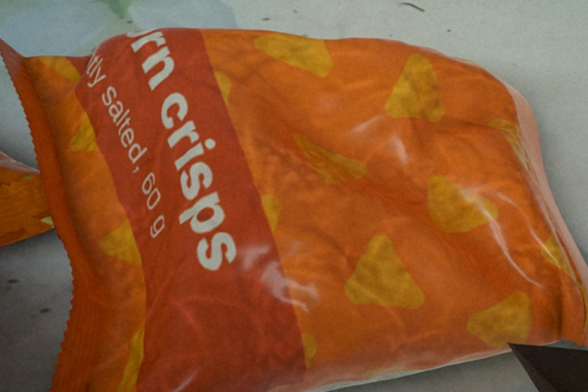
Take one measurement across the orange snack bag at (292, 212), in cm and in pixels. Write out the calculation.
True size ≈ 12.2 cm
Edge pixels: (63, 242), (546, 179)
Size in the image = √((546 - 63)² + (242 - 179)²) = 487 px
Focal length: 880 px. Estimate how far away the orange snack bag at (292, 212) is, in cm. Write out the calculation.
Distance from the camera = focal length × true size / size in the image = 880 × 12.2 / 487 = 22.0 cm
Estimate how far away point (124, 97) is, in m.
0.223
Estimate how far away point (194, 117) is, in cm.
21.0
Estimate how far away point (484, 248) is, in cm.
22.5
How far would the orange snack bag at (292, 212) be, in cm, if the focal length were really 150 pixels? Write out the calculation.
Distance from the camera = focal length × true size / size in the image = 150 × 12.2 / 487 = 3.8 cm
